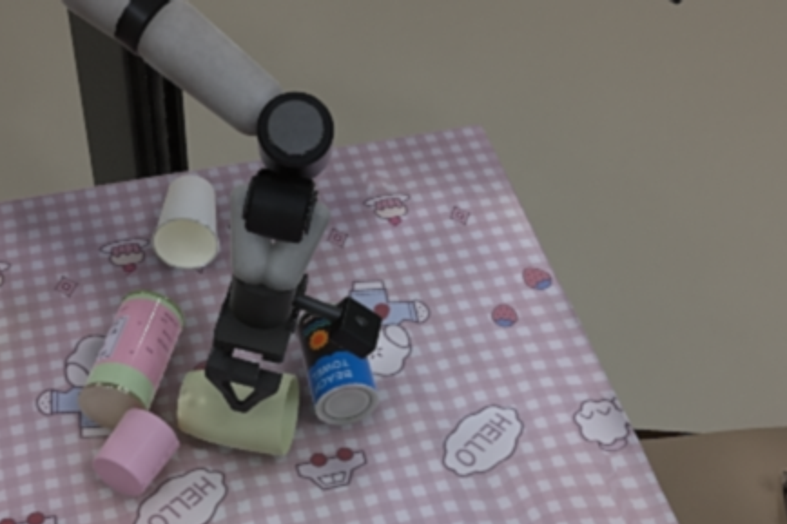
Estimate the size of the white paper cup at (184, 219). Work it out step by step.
Actual span ≈ 10.7 cm
Endpoints: (184, 176), (184, 270)
Span in the image = 270 - 176 = 94 px
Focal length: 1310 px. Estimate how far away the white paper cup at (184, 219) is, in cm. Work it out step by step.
Distance from the camera = focal length × actual span / span in the image = 1310 × 10.7 / 94 = 149.1 cm
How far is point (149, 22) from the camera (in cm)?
107.9
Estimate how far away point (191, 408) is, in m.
1.271
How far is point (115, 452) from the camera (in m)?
1.235
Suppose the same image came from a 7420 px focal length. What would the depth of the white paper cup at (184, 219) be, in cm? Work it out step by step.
Distance from the camera = focal length × actual span / span in the image = 7420 × 10.7 / 94 = 844.6 cm
